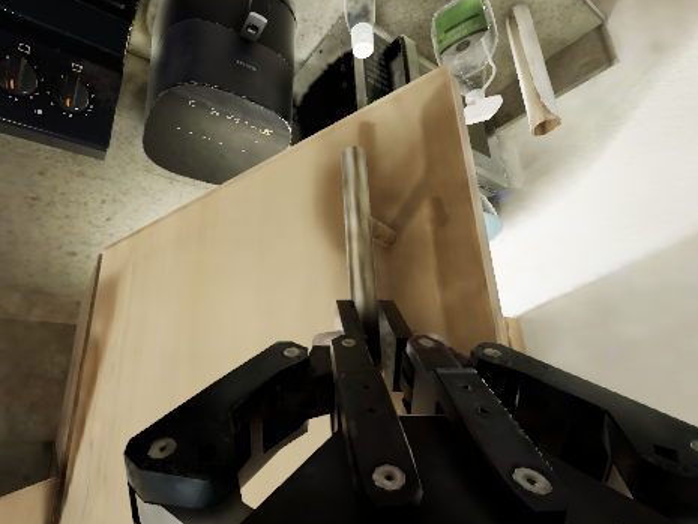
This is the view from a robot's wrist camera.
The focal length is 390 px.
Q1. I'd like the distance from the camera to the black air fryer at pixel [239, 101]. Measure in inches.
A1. 24.3

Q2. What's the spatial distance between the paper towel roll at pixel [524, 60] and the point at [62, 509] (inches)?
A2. 38.9

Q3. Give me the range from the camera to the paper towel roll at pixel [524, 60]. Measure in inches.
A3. 31.7

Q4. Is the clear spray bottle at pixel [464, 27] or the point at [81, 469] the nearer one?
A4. point at [81, 469]

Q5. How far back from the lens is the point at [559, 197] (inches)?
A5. 36.3

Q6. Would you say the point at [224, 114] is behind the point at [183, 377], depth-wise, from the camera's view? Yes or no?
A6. Yes

